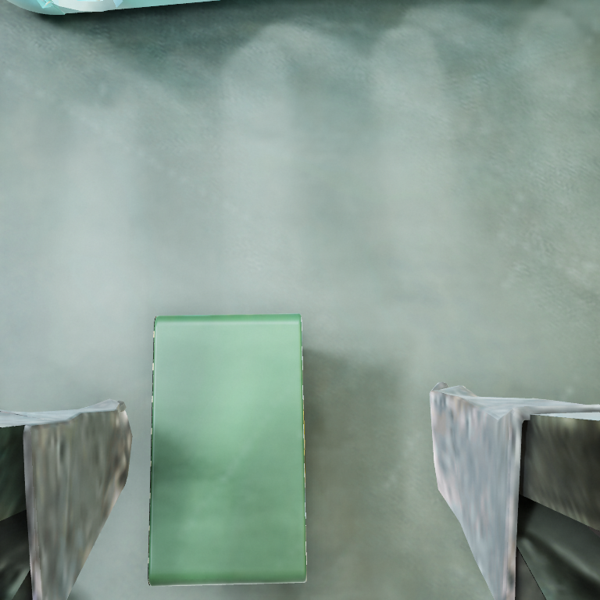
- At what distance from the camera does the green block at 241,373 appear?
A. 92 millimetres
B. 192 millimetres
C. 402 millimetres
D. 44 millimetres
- A. 92 millimetres
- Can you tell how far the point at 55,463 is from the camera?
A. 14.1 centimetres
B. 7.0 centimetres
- B. 7.0 centimetres
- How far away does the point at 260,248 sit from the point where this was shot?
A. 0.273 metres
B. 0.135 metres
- B. 0.135 metres
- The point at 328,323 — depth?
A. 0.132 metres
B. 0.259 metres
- A. 0.132 metres
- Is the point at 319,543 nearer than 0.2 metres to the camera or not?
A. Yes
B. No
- A. Yes
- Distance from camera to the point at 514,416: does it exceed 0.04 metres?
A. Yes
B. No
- A. Yes
